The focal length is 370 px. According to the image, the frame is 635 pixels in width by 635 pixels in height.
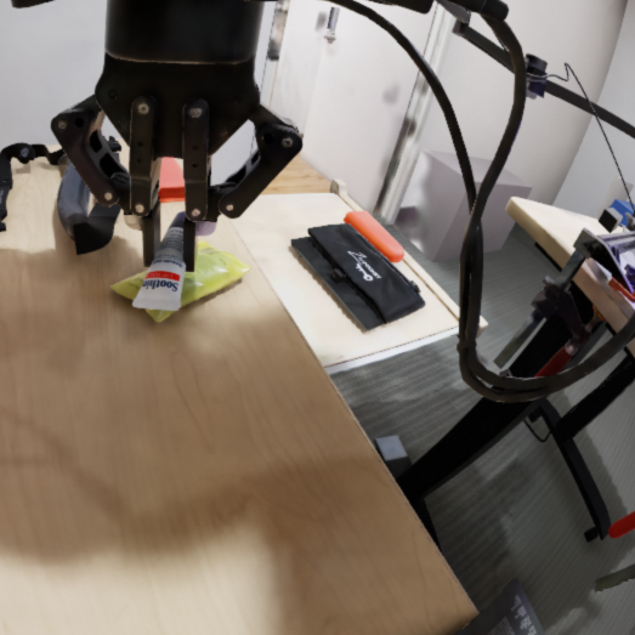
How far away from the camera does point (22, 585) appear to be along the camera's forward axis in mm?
101

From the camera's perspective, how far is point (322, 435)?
0.218 meters

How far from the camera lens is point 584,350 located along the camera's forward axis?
0.459 meters

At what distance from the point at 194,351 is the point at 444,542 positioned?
1026 mm

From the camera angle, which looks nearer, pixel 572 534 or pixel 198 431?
pixel 198 431

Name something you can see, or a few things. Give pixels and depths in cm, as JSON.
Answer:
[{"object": "white tube", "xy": [168, 282], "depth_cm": 19.4}, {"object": "black strap", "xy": [77, 203], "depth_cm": 26.1}, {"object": "black pouch", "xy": [356, 260], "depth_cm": 46.1}]

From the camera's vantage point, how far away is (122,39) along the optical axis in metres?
0.099

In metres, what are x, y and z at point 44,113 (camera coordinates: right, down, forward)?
(-0.887, -0.657, 0.827)

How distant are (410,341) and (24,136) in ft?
4.317

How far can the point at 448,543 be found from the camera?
89.6 centimetres

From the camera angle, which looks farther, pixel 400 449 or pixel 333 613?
pixel 400 449

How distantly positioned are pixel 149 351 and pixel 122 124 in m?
0.144

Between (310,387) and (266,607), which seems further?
(310,387)

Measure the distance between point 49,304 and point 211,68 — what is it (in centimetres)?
20.5

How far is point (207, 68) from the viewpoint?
0.132m

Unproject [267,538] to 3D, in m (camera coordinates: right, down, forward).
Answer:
(-0.021, 0.114, 0.165)

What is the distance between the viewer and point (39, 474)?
14.4 centimetres

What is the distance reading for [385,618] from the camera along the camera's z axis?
14.5 centimetres
